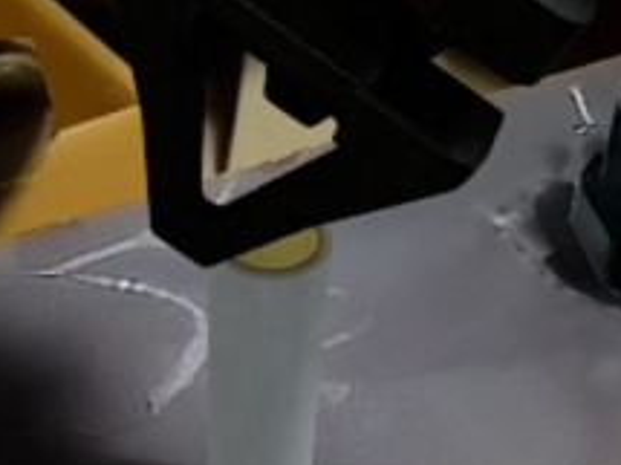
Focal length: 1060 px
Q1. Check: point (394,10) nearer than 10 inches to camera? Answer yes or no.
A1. Yes.

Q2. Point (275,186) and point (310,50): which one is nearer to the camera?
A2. point (310,50)

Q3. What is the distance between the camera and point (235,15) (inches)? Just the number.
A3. 6.2

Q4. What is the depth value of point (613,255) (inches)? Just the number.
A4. 15.6

